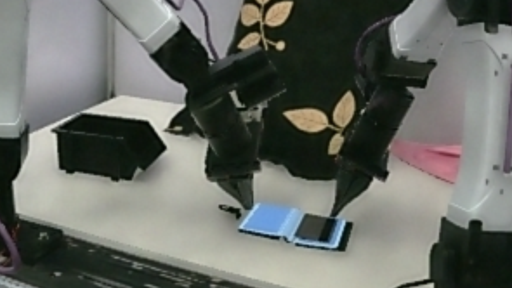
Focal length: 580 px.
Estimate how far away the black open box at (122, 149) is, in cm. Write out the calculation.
Real size ≈ 18.8 cm
Opposite edges: (57, 141), (161, 154)
Size in pixels = √((161 − 57)² + (154 − 141)²) = 105 px
Distance = focal length × real size ÷ size in pixels = 580 × 18.8 ÷ 105 = 103.8 cm
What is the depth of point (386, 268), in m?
0.769
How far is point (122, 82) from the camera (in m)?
1.524
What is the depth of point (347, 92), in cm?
103.4
